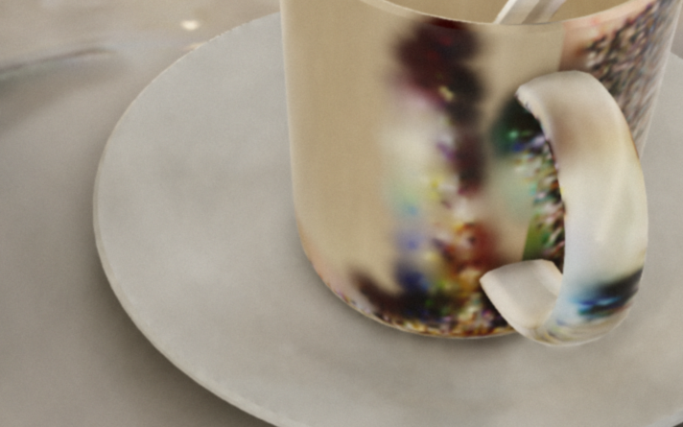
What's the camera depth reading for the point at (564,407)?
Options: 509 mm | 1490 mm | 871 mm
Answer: 509 mm
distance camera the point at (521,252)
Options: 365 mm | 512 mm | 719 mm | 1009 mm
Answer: 512 mm
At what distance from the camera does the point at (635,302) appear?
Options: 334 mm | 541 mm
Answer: 541 mm
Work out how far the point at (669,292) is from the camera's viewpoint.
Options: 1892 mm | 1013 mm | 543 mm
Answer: 543 mm
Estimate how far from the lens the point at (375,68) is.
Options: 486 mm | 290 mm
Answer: 486 mm
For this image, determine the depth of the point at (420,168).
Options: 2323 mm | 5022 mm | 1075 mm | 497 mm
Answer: 497 mm
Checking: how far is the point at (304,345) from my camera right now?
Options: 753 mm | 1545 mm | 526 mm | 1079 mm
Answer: 526 mm
